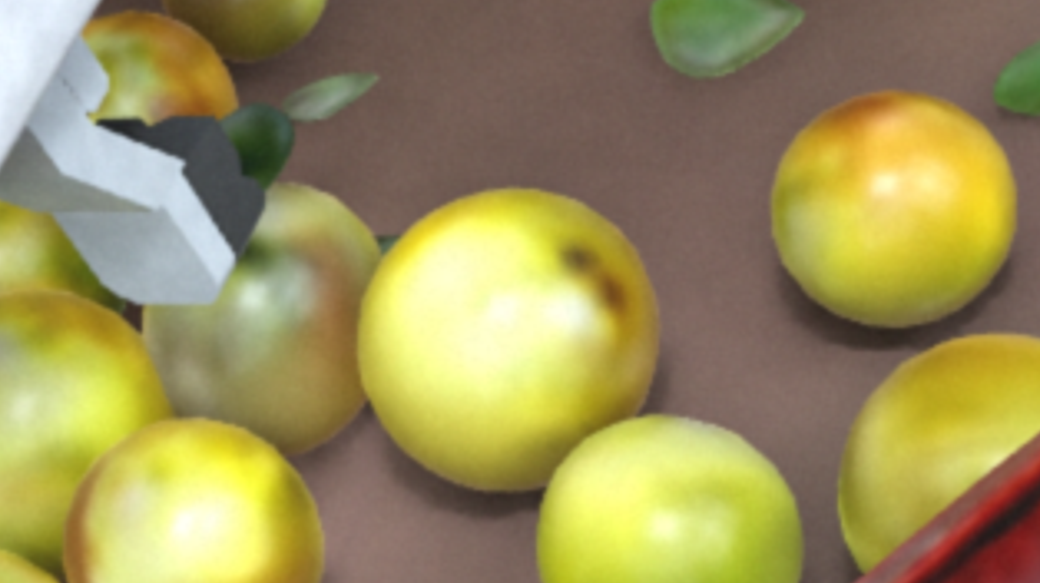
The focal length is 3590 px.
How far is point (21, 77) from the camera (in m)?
0.380
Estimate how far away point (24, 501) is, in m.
0.490
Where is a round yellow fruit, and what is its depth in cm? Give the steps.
Location: (528, 322)
Endpoints: (386, 430), (626, 238)
Size in pixels = sqrt((626 - 386)**2 + (430 - 238)**2) = 307 px
Actual size ~ 4.1 cm
Depth = focal length * actual size / size in pixels = 3590 * 4.1 / 307 = 47.9 cm
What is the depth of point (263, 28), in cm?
57.3
